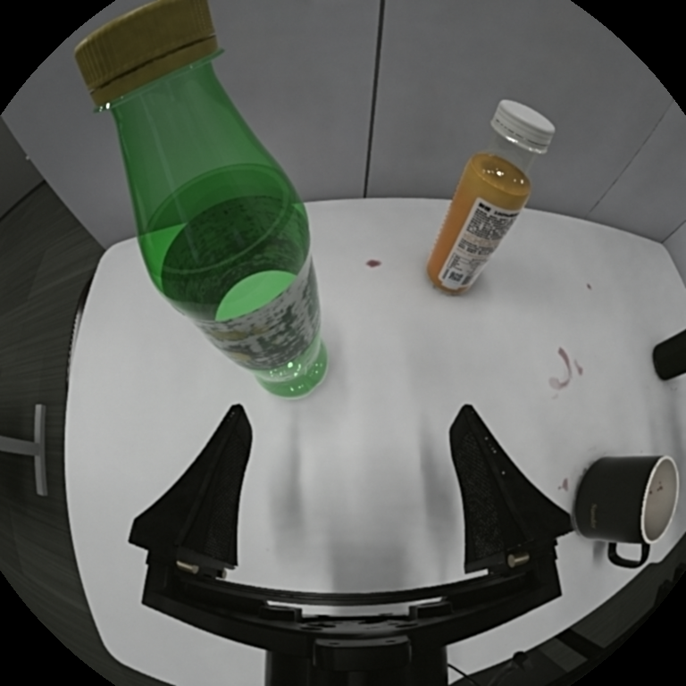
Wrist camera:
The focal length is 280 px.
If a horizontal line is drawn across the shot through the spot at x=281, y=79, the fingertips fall below it.
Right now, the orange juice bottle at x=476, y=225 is 0.164 m from the gripper tips.
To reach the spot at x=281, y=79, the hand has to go left.
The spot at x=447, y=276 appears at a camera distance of 0.247 m.
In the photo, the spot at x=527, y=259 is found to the right of the gripper.
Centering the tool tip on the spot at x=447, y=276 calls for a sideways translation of 0.093 m right.
